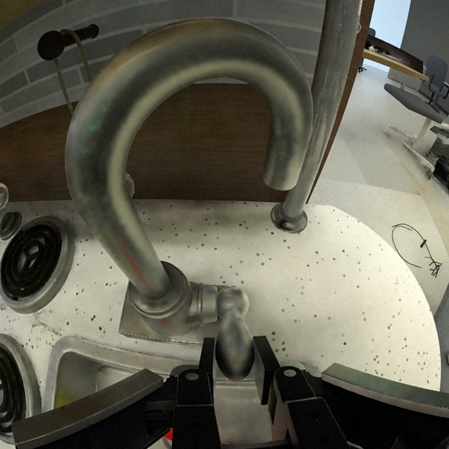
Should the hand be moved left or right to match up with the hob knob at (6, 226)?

Left

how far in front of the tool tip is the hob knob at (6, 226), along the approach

0.107 m

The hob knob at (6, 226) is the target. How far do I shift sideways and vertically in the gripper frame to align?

0.338 m to the left; 0.077 m up

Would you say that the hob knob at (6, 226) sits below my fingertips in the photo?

No

